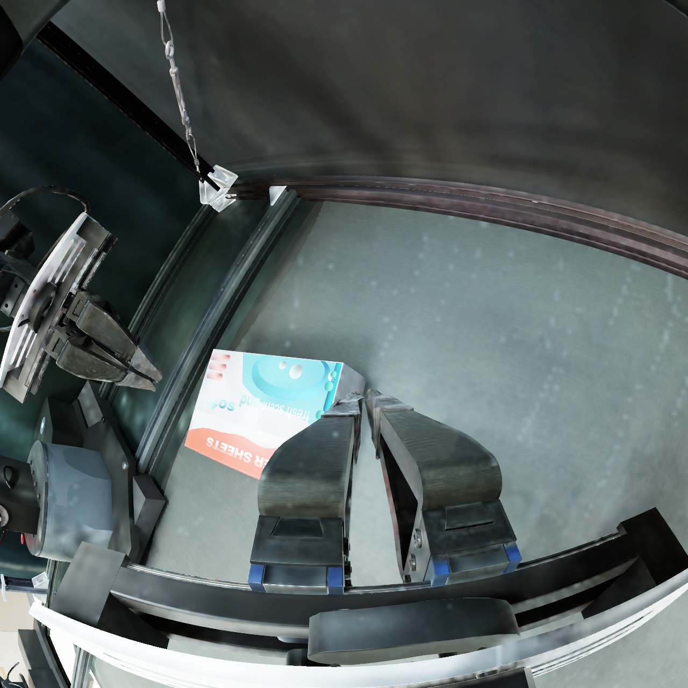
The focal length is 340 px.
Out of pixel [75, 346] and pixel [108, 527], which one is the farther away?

pixel [108, 527]

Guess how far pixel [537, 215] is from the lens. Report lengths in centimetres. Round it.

19 centimeters

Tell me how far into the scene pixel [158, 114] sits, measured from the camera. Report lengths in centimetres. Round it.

31 centimeters

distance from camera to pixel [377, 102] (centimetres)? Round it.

20 centimeters

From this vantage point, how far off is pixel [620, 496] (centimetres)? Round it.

12 centimeters

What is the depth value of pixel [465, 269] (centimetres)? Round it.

22 centimeters

